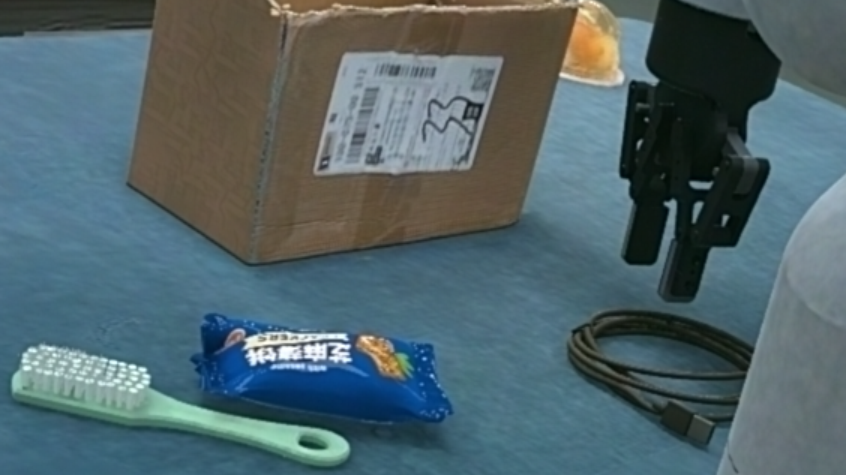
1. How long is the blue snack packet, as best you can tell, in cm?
Around 12.1 cm.
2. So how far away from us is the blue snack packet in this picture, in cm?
Around 85.5 cm.
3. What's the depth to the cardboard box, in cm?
Around 97.9 cm.
